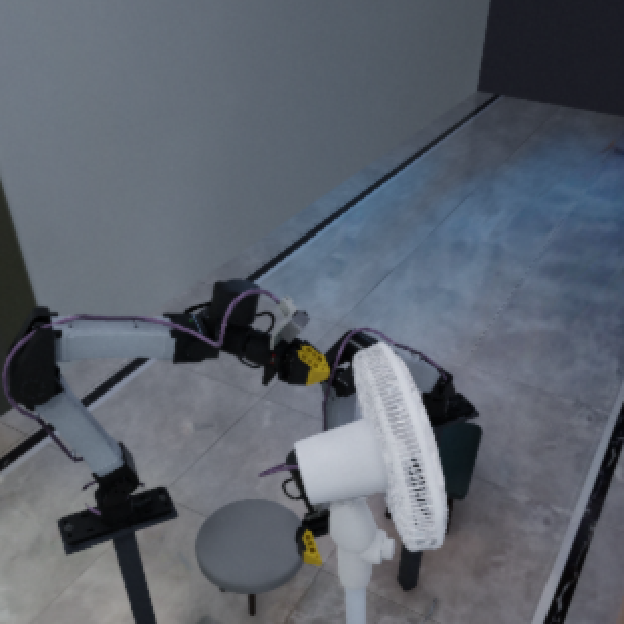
Comparing how far the small grey round stool at pixel (242, 530) and the spot at (184, 343) are from the camera, the nearer is the spot at (184, 343).
The distance of the small grey round stool at pixel (242, 530) from the spot at (184, 343) is about 30.3 in.
Looking through the camera, the spot at (73, 337) is about 41.5 in away.
The depth of the spot at (57, 353) is 41.4 in.
